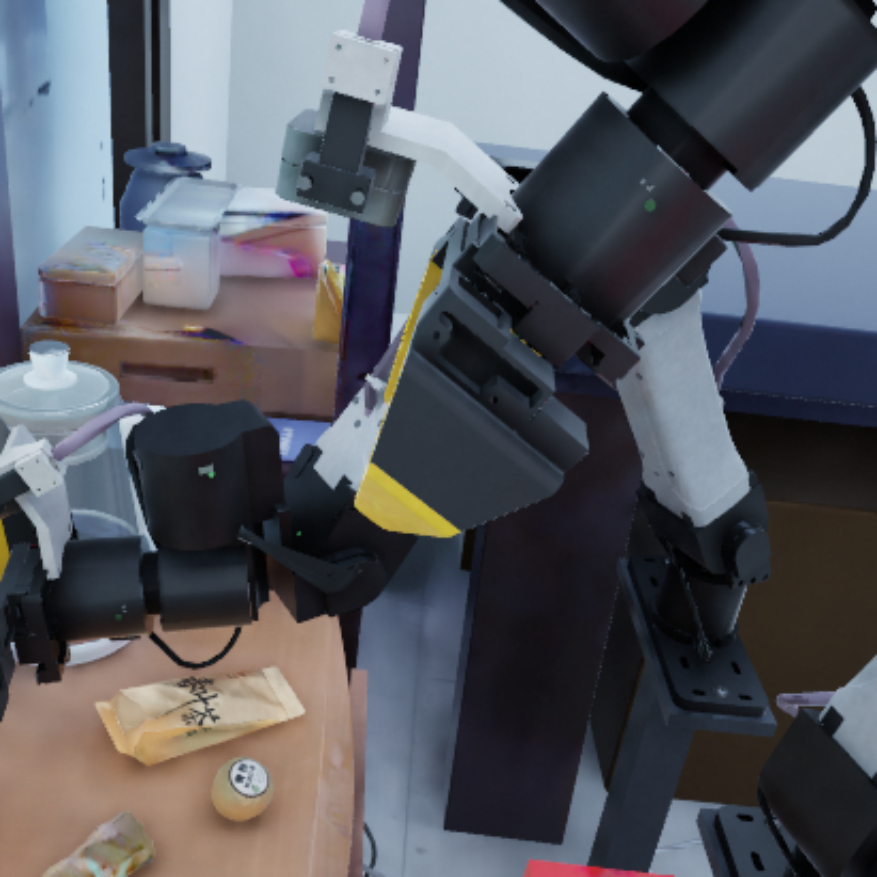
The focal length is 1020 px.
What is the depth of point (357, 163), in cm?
30.7
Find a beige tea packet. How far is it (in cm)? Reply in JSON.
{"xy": [248, 700], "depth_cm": 68.7}
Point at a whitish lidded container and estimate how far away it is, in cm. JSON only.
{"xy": [193, 257], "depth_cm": 85.4}
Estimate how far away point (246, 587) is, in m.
0.552
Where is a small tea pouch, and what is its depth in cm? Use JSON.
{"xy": [97, 858], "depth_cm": 55.8}
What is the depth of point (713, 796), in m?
1.268
